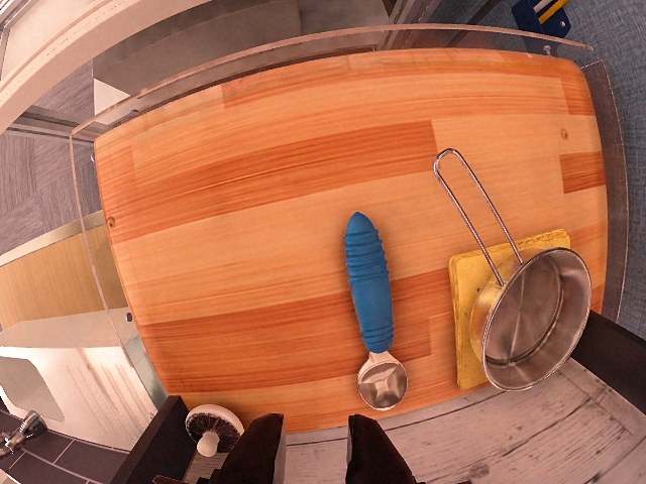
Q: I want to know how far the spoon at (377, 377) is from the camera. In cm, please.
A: It's roughly 17.7 centimeters from the lens.
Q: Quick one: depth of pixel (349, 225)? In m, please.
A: Roughly 0.152 meters.
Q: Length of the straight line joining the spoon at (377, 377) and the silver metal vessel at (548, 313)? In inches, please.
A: About 5.6 inches apart.
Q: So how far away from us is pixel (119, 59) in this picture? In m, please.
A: It's about 0.301 meters away.
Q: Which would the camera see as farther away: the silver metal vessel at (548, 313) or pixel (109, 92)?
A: Farther: pixel (109, 92)
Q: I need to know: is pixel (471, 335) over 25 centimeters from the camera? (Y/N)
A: N.
